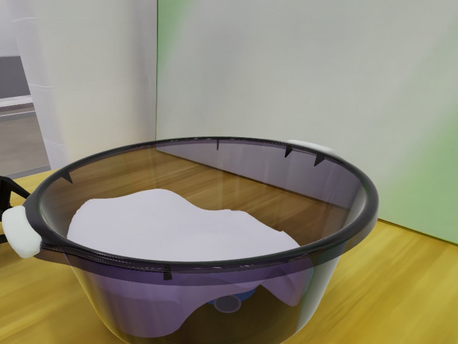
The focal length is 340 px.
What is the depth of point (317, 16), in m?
0.603
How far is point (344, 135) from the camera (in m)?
0.611
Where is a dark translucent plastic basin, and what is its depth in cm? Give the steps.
Location: (201, 300)
Edge pixels: (13, 249), (350, 249)
Size in the image = 350 - 13 = 337 px
True size: about 25.7 cm
Depth = focal length * true size / size in the image = 340 * 25.7 / 337 = 25.9 cm
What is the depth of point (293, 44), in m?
0.646
